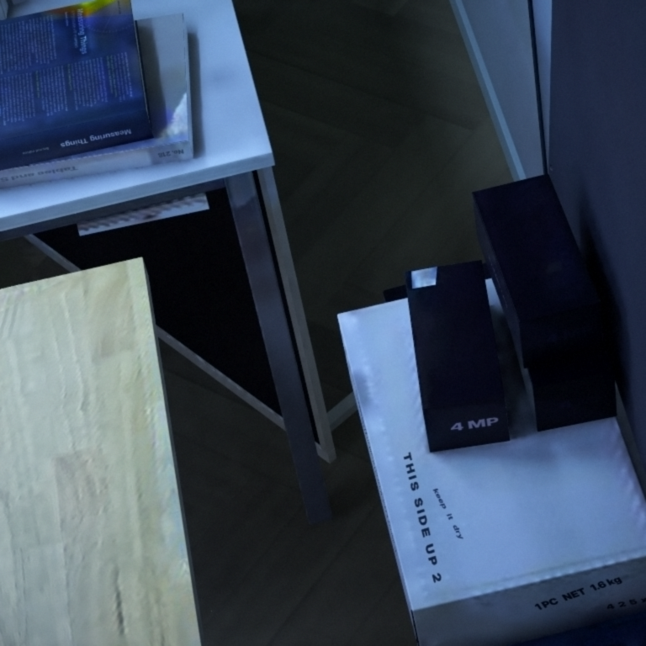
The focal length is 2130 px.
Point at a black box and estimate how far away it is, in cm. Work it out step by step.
Pixel: (471, 394)
Endpoints: (416, 361), (496, 350)
Size in the image = √((496 - 416)² + (361 - 350)²) = 81 px
True size ≈ 8.7 cm
Distance = focal length · true size / size in the image = 2130 · 8.7 / 81 = 228.8 cm
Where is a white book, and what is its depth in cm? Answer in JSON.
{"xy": [166, 50], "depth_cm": 248.7}
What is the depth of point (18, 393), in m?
2.250
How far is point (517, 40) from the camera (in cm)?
299.5
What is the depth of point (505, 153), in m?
3.353
